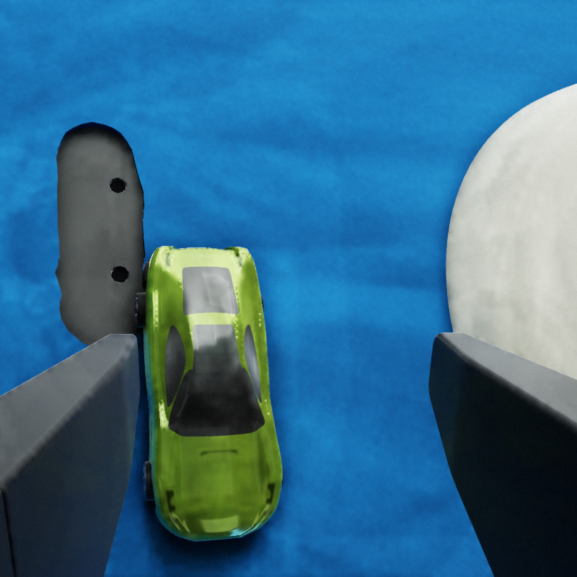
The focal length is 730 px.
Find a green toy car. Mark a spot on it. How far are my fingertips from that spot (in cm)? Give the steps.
Where the fingertips would meet: pixel (284, 367), depth ≈ 11.2 cm
Green toy car: pixel (232, 437), depth ≈ 18.1 cm
Forward = object depth - fingertip depth = 18.1 - 11.2 = 6.9 cm
Right of the fingertips ≈ -0.7 cm
Down from the fingertips ≈ 2.5 cm
Straight-line distance = √(forward² + right² + down²) = √(6.9² + (-0.7)² + 2.5²) = 7.4 cm
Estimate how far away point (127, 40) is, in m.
0.238
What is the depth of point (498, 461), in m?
0.087
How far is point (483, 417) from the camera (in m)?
0.091
